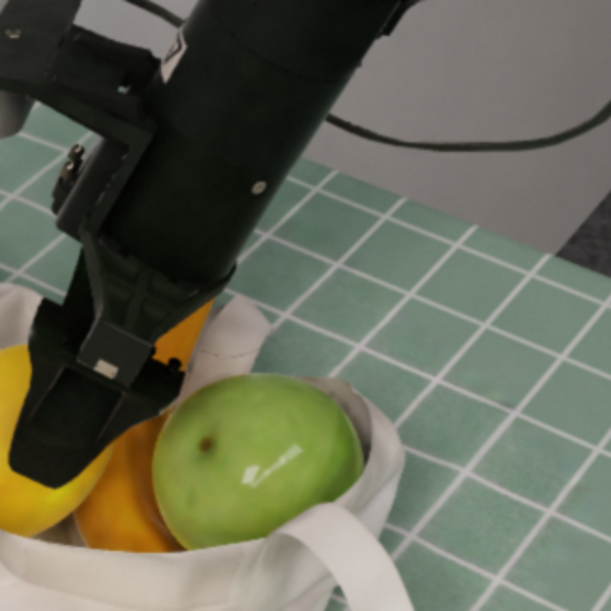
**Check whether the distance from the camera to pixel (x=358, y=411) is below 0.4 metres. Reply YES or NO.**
NO.

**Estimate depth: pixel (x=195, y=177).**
0.686 metres.

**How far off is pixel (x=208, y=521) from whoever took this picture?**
0.742 metres.

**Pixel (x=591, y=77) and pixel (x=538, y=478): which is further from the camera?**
Pixel (x=591, y=77).

